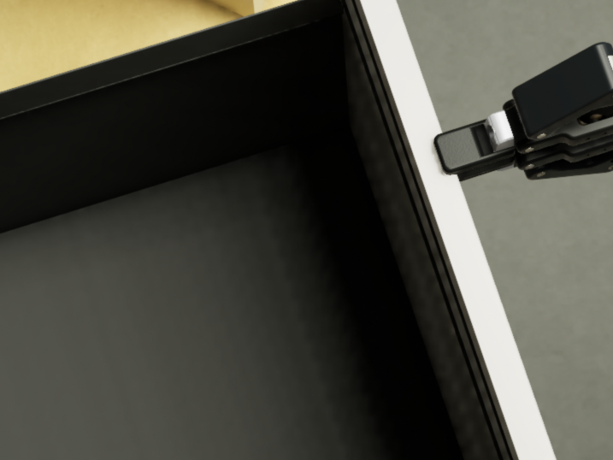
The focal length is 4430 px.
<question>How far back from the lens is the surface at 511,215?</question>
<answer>The scene depth at the surface at 511,215 is 12.8 feet.</answer>
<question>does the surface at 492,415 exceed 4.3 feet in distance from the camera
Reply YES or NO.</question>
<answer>YES</answer>
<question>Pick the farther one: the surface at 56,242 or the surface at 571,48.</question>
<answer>From the camera's viewpoint, the farther of the surface at 56,242 and the surface at 571,48 is the surface at 571,48.</answer>
